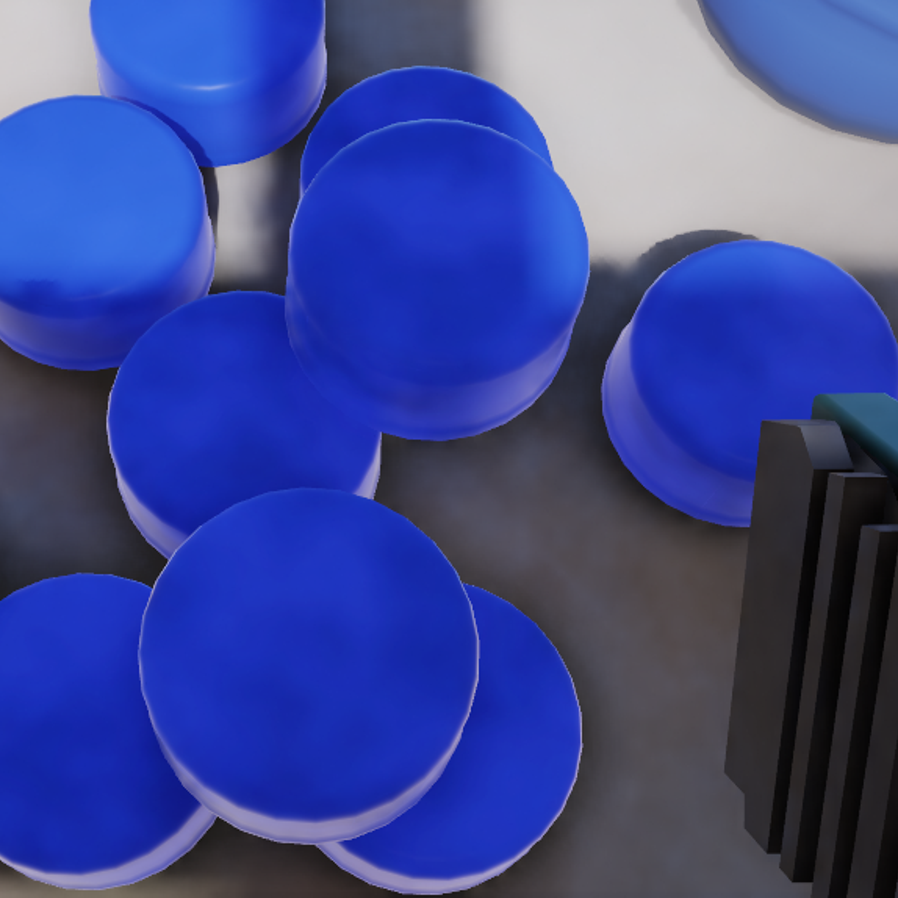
Tell me how wide the blue bottle cap seen at [340, 675] is. Answer: roughly 27 mm
